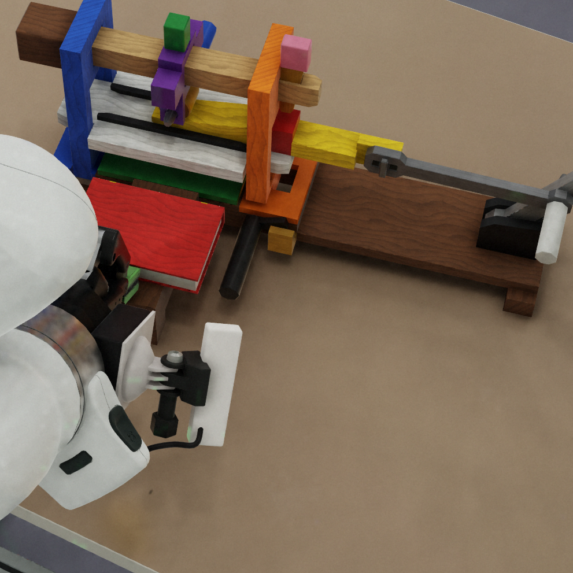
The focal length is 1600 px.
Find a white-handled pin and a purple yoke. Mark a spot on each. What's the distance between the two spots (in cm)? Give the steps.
White-handled pin: pixel (555, 220), depth ≈ 114.1 cm
Purple yoke: pixel (172, 83), depth ≈ 114.6 cm
Difference in the image plane ≈ 29.1 cm
Depth difference = 114.6 - 114.1 = 0.5 cm
Distance = √(difference in the image plane² + depth difference²) = √(29.1² + 0.5²) = 29.1 cm
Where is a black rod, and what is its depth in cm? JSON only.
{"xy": [243, 256], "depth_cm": 119.9}
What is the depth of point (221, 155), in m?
1.20
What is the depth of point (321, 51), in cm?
138.1
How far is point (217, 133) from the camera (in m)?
1.20
